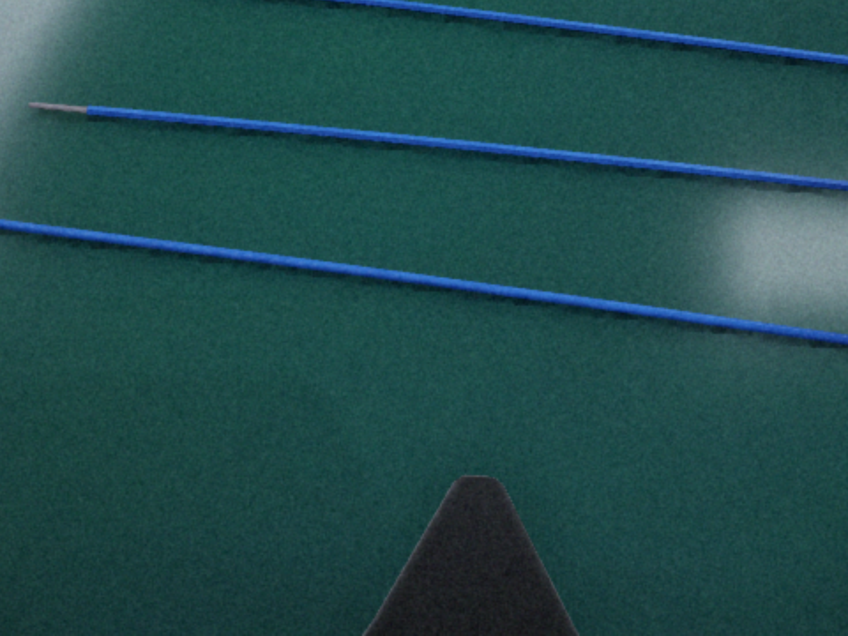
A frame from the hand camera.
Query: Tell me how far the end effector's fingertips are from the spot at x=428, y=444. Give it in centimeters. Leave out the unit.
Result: 3.2
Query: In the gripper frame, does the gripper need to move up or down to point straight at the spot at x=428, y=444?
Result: down
